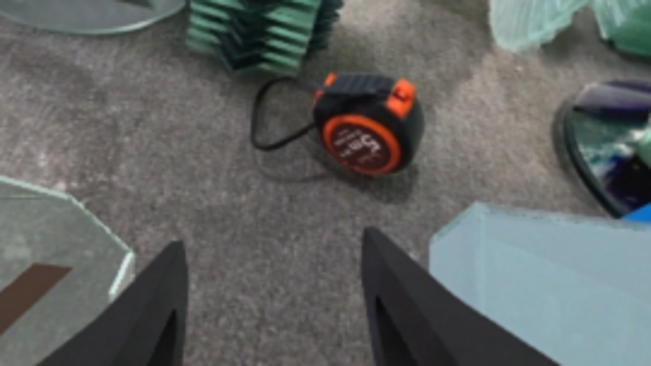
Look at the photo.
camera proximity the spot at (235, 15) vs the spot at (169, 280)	The spot at (169, 280).
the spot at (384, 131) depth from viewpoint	29 cm.
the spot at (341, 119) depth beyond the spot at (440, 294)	21 cm.
